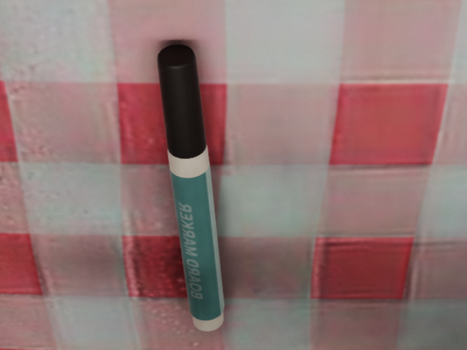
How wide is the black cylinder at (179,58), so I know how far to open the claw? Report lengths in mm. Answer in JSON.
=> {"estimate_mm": 14}
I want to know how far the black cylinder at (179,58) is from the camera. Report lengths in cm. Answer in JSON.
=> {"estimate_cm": 34.9}
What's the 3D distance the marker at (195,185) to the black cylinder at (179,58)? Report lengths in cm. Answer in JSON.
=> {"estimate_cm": 5.7}
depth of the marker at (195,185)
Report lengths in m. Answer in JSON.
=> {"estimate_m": 0.386}
